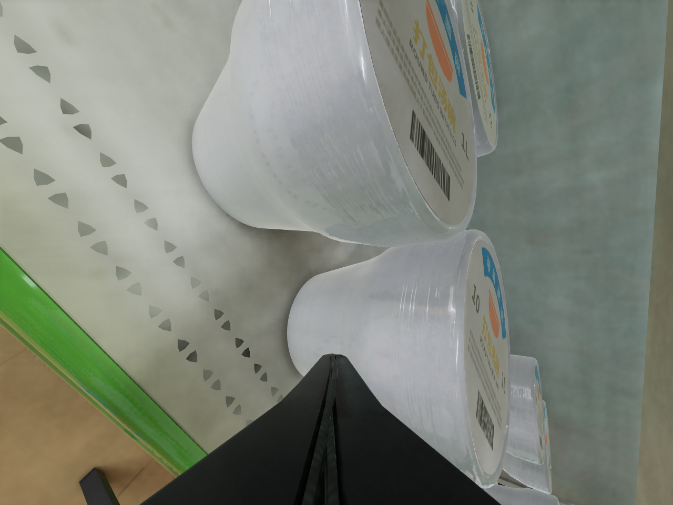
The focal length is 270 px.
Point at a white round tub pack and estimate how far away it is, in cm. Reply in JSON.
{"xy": [305, 77], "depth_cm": 7.5}
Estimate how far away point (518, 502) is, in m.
0.579
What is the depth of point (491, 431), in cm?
14.3
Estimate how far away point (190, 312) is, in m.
0.158
